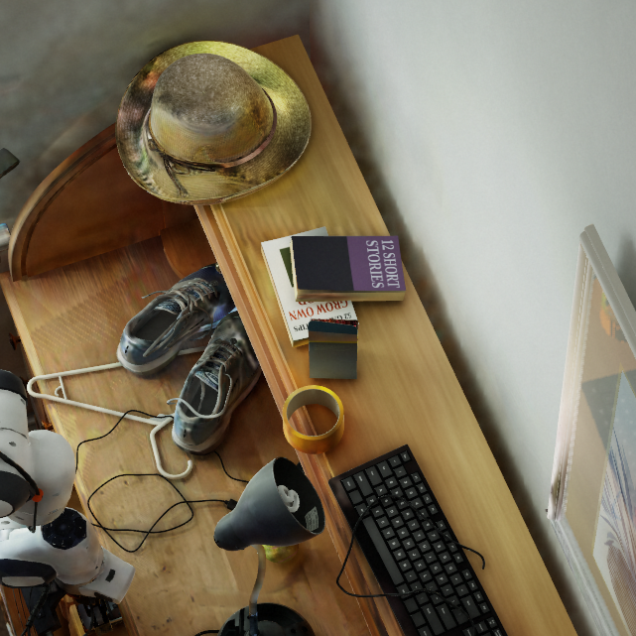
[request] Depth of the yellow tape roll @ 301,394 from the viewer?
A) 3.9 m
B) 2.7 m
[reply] A
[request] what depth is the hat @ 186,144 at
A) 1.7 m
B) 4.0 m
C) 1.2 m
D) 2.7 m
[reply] B
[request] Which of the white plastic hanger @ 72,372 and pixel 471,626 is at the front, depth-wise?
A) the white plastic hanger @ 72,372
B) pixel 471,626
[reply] B
